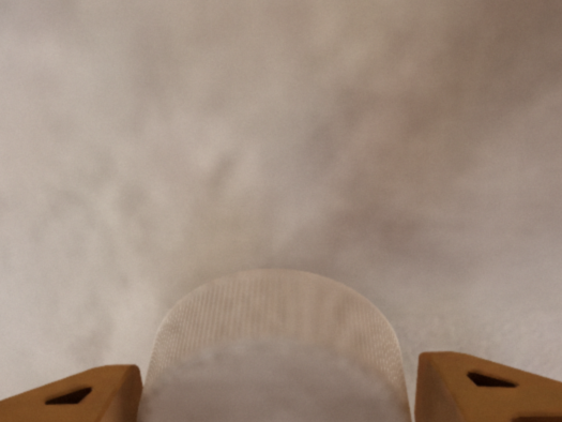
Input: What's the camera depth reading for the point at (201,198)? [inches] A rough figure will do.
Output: 5 inches
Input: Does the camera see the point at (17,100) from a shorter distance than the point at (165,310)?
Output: yes
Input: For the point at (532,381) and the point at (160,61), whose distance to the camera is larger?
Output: the point at (160,61)
